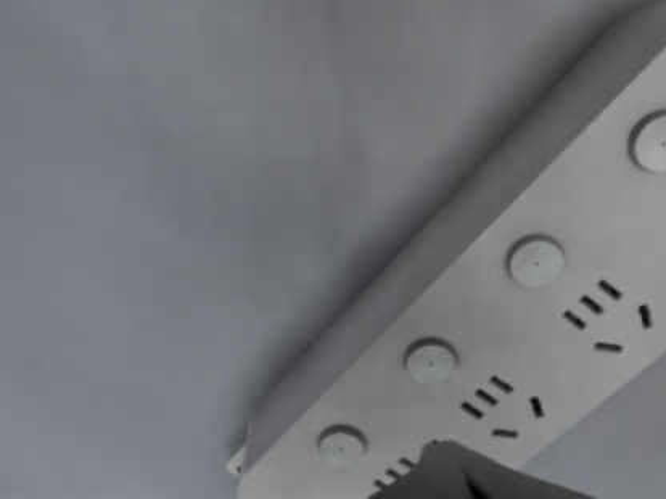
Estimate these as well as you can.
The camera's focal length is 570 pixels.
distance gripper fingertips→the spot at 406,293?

4.8 cm

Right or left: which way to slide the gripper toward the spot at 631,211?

Right

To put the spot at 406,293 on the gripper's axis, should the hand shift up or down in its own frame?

Up

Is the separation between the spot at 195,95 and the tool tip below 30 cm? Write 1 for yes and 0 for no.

1

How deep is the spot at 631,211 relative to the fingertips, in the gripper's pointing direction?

2.0 cm

